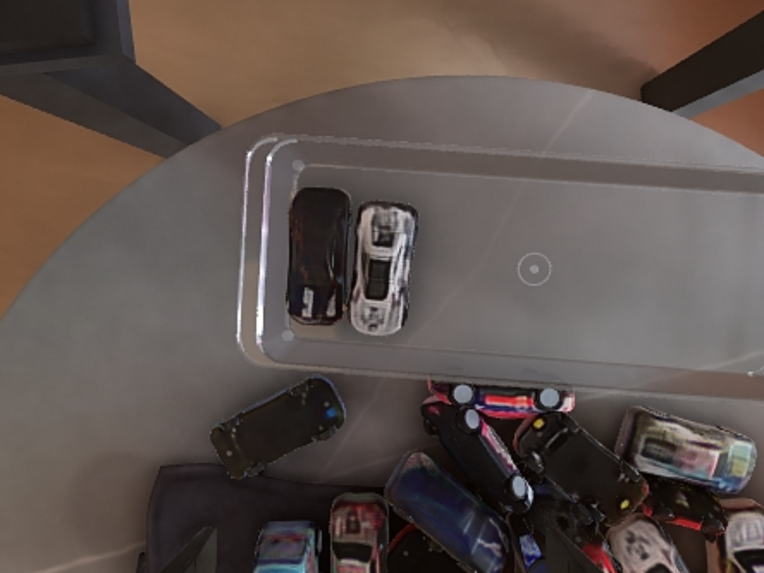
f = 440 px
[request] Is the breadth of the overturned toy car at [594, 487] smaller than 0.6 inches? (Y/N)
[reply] N
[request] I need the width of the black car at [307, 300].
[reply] 1.1 inches
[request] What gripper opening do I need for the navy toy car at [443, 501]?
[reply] 1.1 inches
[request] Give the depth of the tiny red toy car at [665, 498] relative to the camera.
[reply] 8.6 inches
